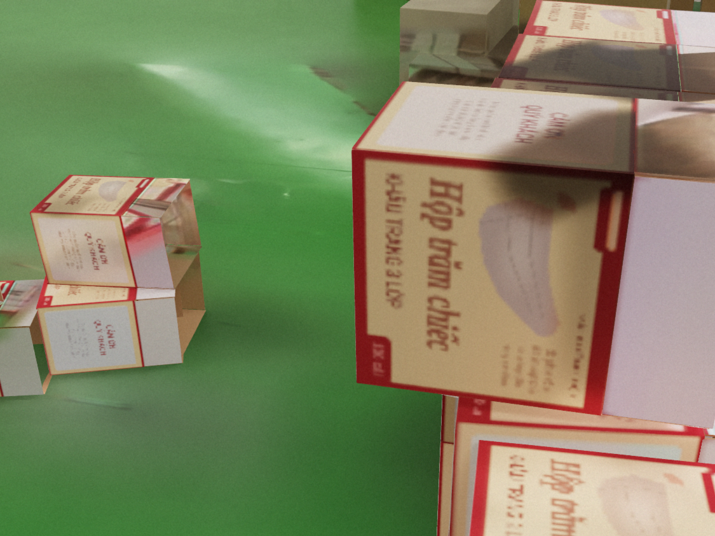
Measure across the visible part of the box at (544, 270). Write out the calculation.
Actual span: about 26.0 cm
Endpoints: (528, 406), (567, 93)
Span in pixels = sqrt((567 - 528)^2 + (406 - 93)^2) = 315 px
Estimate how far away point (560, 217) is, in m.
0.68
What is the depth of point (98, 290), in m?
2.06
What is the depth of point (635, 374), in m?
0.73
